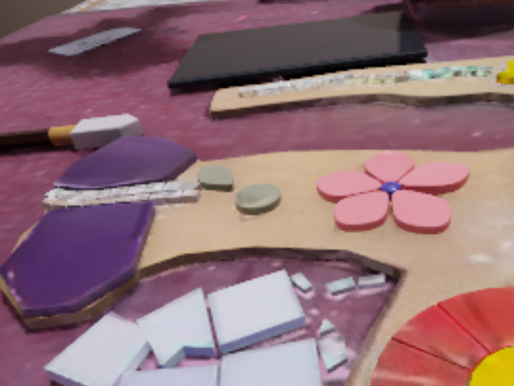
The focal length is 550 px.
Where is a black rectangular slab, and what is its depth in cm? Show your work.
Position in the image: (365, 45)
Opposite edges: (180, 62), (417, 33)
Apparent span = √((417 − 180)² + (62 − 33)²) = 239 px
Real span ≈ 12.1 cm
Distance = focal length × real span ÷ apparent span = 550 × 12.1 ÷ 239 = 27.8 cm
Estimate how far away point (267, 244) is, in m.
0.146
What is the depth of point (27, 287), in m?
0.138
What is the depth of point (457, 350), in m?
0.106
